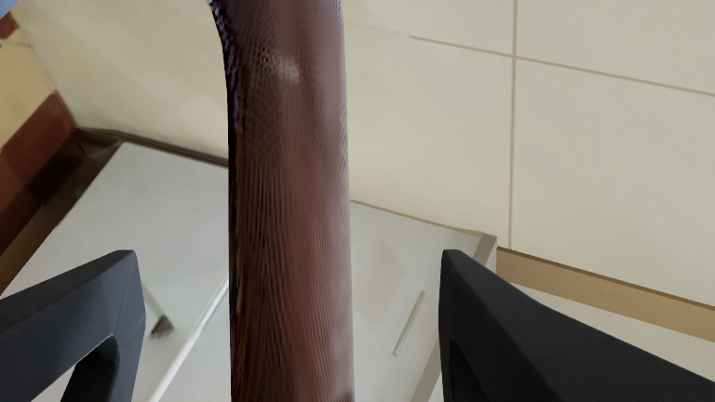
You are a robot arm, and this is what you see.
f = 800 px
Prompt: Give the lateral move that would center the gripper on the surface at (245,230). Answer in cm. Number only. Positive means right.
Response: -1.1

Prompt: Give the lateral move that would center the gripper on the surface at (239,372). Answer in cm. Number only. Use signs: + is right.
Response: -1.2

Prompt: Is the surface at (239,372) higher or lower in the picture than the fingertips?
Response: lower

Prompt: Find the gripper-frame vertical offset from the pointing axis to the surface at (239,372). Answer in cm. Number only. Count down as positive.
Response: +3.2

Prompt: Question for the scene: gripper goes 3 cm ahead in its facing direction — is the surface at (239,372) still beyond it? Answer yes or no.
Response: no

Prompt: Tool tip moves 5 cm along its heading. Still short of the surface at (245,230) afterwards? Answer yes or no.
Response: no

